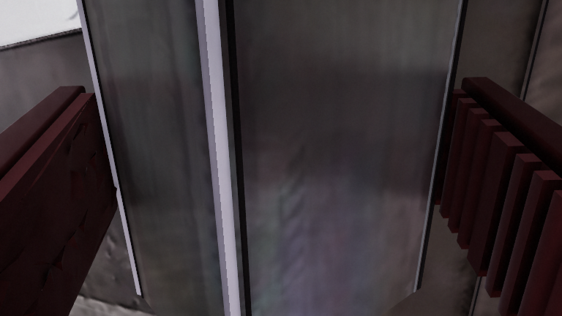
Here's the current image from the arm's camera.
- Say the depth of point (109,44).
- approximately 6.4 cm
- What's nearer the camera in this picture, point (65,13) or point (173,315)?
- point (173,315)
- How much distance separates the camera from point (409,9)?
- approximately 6.1 cm
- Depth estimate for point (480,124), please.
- approximately 6.5 cm
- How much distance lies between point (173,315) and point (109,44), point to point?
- approximately 4.4 cm
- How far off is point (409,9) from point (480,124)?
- approximately 1.8 cm
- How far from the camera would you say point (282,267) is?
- approximately 6.4 cm
